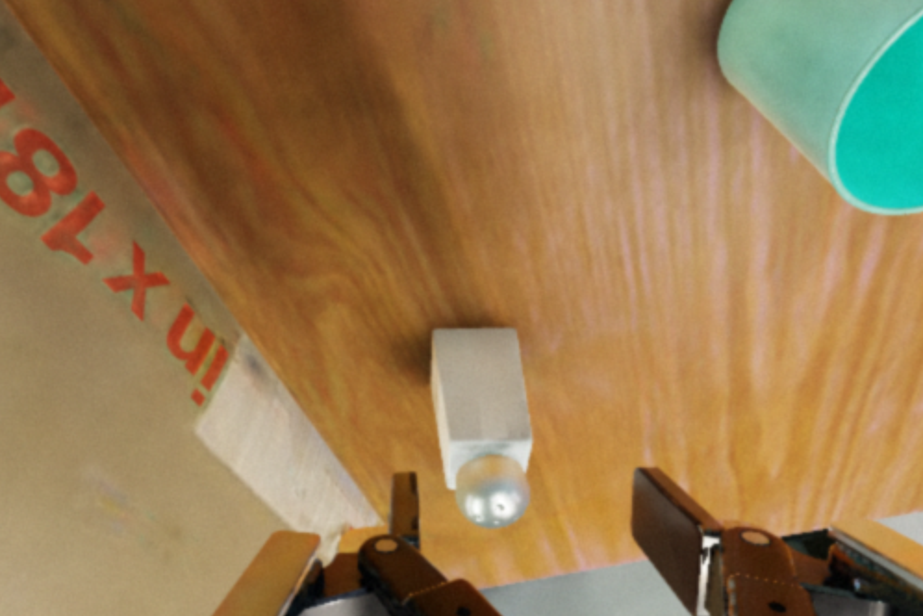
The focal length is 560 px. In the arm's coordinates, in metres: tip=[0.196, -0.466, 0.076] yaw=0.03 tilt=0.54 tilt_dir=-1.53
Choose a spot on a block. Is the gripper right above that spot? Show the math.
Block: at (460, 381)
Going straight down, the gripper lands at: (485, 315)
Error right in the picture: about -0.012 m
Error up in the picture: about -0.008 m
Picture right, in the arm's axes = (cos(yaw), sin(yaw)) = (cos(0.03), sin(0.03)) = (1.000, 0.030)
Picture up, in the arm's axes = (-sin(yaw), cos(yaw)) = (-0.030, 1.000)
Move = error right * picture right + error up * picture up = -0.012 * (1.000, 0.030) + (-0.008) * (-0.030, 1.000) = (-0.012, -0.008) m
New position = tip + move = (0.196, -0.466) + (-0.012, -0.008) = (0.184, -0.474) m
Length of the move = sqrt((-0.012)^2 + (-0.008)^2) = 0.014 m
Lined up (within 0.02 m)? 0.014 < 0.02, so yes
